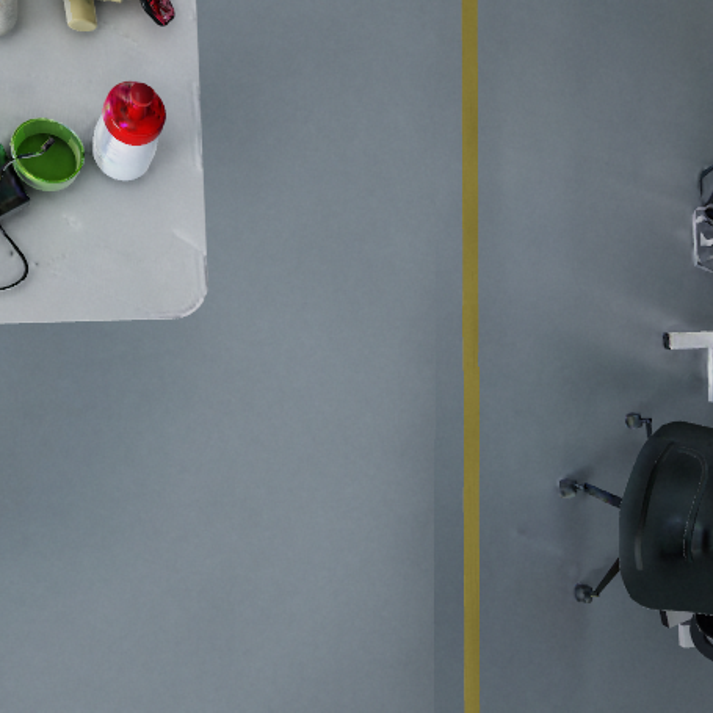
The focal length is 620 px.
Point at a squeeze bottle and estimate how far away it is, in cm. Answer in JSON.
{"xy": [135, 127], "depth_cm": 50.1}
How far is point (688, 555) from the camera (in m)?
1.233
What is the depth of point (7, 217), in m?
0.589
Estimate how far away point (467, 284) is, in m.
1.764
